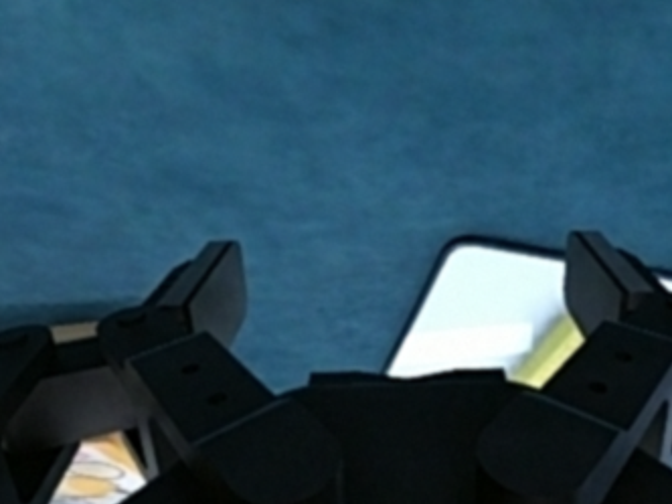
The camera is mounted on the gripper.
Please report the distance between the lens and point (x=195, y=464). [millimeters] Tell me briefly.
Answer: Point (x=195, y=464) appears at a camera distance of 70 millimeters.
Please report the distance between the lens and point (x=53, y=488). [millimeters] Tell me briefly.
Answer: Point (x=53, y=488) appears at a camera distance of 106 millimeters.
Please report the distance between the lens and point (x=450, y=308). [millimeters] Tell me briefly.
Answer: Point (x=450, y=308) appears at a camera distance of 304 millimeters.
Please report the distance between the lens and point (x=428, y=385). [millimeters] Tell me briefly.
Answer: Point (x=428, y=385) appears at a camera distance of 85 millimeters.
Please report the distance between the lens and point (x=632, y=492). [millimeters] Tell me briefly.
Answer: Point (x=632, y=492) appears at a camera distance of 63 millimeters.
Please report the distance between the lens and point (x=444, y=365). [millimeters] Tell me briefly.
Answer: Point (x=444, y=365) appears at a camera distance of 349 millimeters.
